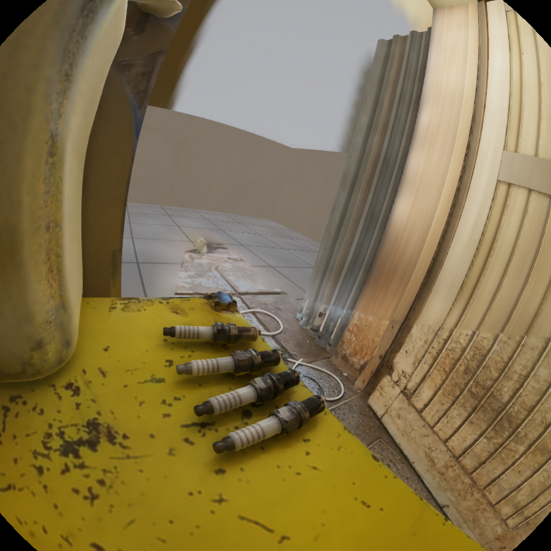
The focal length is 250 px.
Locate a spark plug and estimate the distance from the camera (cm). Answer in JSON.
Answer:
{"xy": [281, 422], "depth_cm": 13.4}

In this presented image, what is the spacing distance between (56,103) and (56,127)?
0.012 m

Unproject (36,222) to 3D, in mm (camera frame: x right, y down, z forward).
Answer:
(-113, -26, 77)

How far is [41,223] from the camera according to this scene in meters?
0.080

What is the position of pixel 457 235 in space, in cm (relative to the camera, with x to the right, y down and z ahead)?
(61.6, -13.9, 67.5)

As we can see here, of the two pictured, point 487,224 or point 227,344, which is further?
point 487,224

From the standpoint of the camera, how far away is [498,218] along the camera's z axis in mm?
534

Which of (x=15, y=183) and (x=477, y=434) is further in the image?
(x=477, y=434)

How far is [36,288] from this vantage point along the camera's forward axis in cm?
8.5

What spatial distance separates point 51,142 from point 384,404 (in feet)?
3.645

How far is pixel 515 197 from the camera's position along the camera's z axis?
1.546 feet

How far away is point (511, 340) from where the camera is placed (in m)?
0.454

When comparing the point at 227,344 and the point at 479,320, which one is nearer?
the point at 227,344

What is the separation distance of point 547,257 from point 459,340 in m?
0.385

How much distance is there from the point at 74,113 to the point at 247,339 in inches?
8.51

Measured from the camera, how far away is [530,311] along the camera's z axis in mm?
412

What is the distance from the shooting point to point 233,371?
179 mm

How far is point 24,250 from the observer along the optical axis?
7.3 cm
